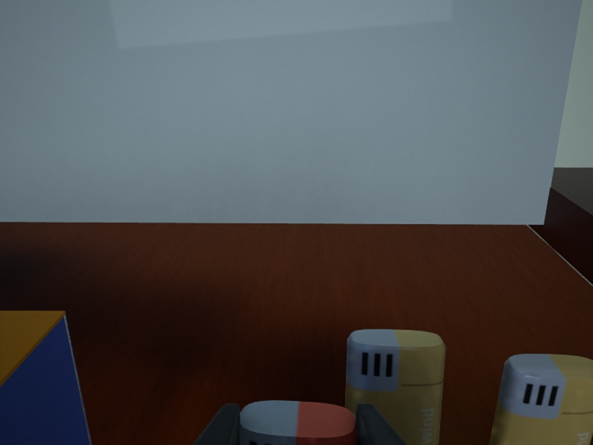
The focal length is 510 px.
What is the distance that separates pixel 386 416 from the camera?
130 mm

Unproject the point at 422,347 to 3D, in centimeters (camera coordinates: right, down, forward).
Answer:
(3.1, 3.1, 12.7)

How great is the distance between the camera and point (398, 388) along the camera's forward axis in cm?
12.8

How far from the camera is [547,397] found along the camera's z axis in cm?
12.8

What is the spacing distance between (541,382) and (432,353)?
0.028 meters

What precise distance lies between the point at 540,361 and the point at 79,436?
129mm

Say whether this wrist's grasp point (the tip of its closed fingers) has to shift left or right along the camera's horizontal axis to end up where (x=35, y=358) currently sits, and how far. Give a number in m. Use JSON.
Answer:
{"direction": "left", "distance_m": 0.063}

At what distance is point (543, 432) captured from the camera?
0.434 ft

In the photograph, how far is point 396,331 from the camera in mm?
135

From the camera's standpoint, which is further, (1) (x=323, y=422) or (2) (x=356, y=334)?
(2) (x=356, y=334)

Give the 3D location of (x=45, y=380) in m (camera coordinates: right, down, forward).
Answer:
(-0.063, 0.040, 0.128)

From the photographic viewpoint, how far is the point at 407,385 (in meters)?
0.128

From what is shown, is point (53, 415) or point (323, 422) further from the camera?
point (53, 415)

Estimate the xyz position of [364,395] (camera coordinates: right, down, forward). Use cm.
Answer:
(1.7, 4.4, 13.0)

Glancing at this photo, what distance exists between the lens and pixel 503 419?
0.443ft

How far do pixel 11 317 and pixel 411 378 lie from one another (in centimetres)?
10.5

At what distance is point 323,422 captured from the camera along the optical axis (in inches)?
4.03

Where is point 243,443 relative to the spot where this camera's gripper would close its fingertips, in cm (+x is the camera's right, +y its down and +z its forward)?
(-1.1, 0.2, -0.3)

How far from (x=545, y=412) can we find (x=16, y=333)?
0.443 feet

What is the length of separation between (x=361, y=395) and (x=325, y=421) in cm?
3.0

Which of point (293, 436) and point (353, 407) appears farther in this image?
point (353, 407)

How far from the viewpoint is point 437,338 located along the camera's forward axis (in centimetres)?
13.1

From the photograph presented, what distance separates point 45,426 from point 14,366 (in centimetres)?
2.2

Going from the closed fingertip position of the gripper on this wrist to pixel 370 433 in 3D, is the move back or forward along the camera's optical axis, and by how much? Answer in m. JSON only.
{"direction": "back", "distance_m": 0.017}

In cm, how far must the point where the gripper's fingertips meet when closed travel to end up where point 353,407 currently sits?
3.1
